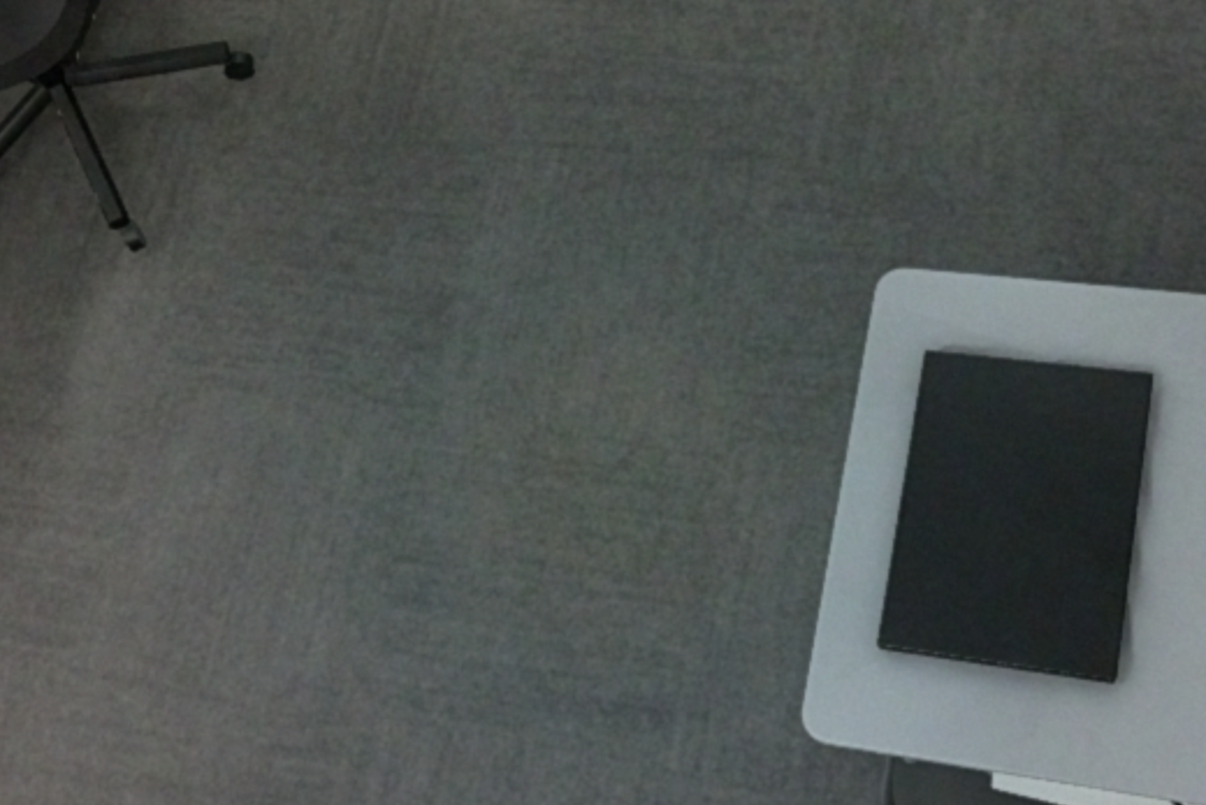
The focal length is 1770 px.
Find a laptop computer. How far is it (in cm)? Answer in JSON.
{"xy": [1040, 583], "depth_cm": 173.0}
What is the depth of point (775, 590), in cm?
265.3
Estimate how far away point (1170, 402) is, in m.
1.782
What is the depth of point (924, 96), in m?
2.877
